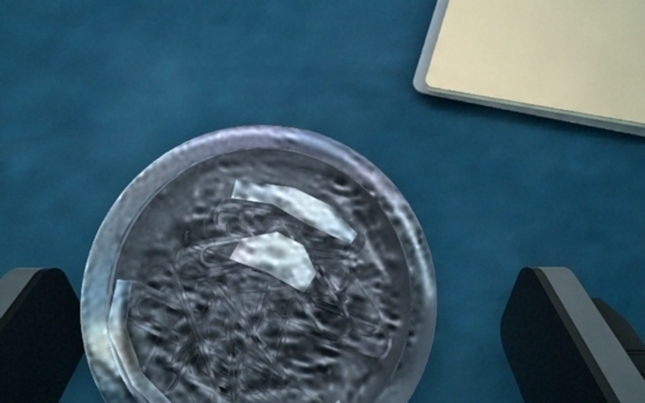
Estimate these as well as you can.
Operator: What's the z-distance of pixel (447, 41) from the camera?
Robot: 115 mm, roughly.
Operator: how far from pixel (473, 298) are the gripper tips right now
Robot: roughly 54 mm
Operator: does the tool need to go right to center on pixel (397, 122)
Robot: Yes.
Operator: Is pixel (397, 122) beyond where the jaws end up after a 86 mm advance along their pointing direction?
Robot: No.
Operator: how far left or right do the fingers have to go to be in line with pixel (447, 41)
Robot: Probably 40 mm right.
